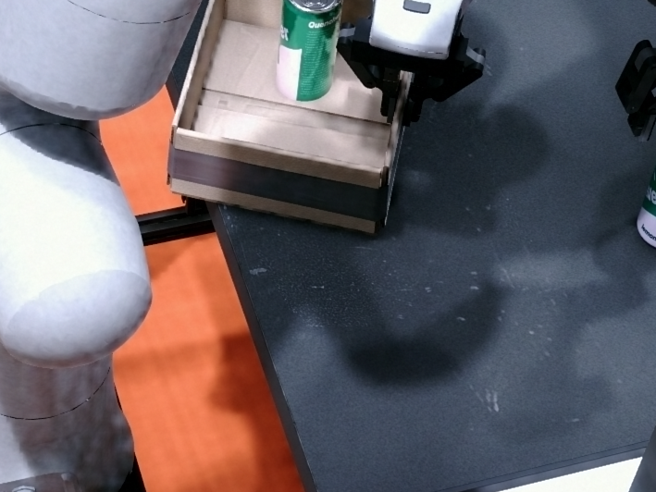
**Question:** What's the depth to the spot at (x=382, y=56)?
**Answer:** around 1.60m

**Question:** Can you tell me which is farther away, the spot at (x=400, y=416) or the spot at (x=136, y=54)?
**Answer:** the spot at (x=400, y=416)

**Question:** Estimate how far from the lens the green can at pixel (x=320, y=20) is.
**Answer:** around 1.75m

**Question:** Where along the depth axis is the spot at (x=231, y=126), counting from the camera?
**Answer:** around 1.82m

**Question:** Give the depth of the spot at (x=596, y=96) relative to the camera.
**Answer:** around 1.89m

